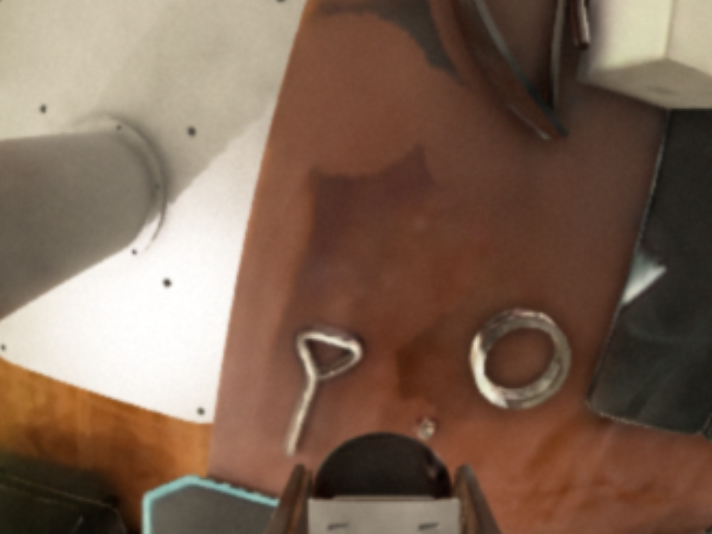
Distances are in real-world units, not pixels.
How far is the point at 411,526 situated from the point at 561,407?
174 millimetres

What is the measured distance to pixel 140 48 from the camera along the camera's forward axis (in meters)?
0.528

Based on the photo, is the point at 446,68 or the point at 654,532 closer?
the point at 446,68

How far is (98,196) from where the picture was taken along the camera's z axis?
1.462 feet

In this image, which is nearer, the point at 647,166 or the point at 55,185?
the point at 647,166

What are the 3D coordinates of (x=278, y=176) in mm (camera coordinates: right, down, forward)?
(-32, -38, 206)

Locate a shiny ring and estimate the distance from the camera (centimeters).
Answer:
(543,393), 21.2 centimeters

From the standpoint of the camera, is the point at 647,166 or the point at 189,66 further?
the point at 189,66

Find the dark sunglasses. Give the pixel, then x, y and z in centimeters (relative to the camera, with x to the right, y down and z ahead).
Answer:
[526, 96], at (5.8, -6.0, 16.2)

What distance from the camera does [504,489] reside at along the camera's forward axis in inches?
9.50

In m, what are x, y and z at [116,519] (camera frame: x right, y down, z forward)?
(-0.634, 0.634, 1.091)

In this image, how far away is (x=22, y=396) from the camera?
110.2cm

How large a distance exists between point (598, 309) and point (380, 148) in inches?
4.77

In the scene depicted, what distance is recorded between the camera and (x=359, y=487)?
0.169 meters

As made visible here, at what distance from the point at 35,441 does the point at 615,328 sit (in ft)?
4.712

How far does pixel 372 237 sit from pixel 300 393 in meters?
0.082

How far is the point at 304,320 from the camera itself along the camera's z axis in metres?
0.222

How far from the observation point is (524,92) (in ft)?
0.524

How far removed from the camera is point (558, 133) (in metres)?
0.172
